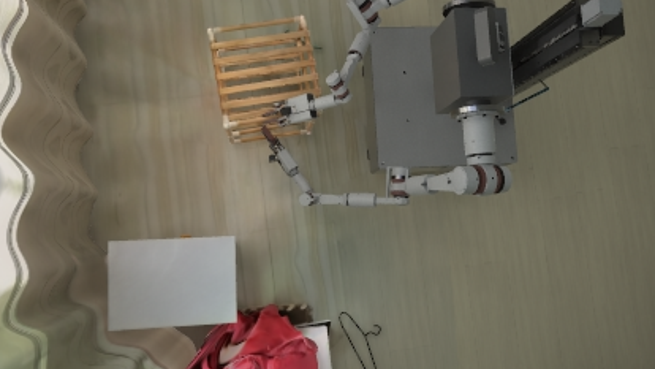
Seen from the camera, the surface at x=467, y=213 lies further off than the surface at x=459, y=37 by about 1.0 m.
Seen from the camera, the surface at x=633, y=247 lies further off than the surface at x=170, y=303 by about 0.6 m.
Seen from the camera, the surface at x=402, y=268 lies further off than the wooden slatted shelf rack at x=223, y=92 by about 0.6 m.
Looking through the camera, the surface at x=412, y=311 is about 2.7 m away.
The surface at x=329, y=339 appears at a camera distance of 2.7 m.
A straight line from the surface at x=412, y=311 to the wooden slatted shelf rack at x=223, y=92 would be 1.3 m long.
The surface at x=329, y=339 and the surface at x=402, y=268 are 0.4 m apart.
